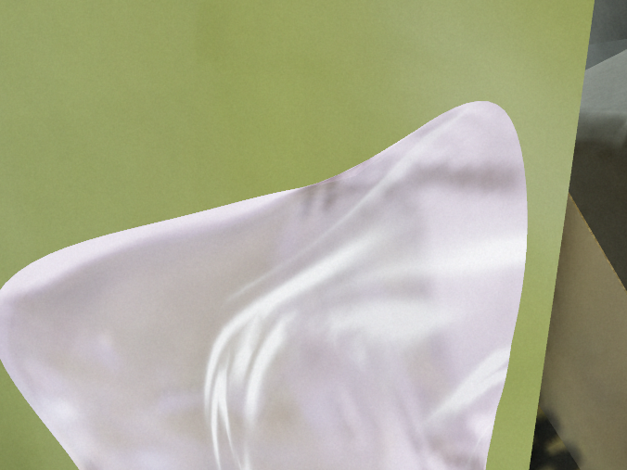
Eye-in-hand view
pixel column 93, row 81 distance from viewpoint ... 12.1 cm
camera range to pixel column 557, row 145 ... 12.6 cm
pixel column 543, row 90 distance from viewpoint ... 12.4 cm
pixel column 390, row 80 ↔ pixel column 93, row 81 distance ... 4.6 cm
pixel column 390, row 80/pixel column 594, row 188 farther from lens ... pixel column 594, row 188
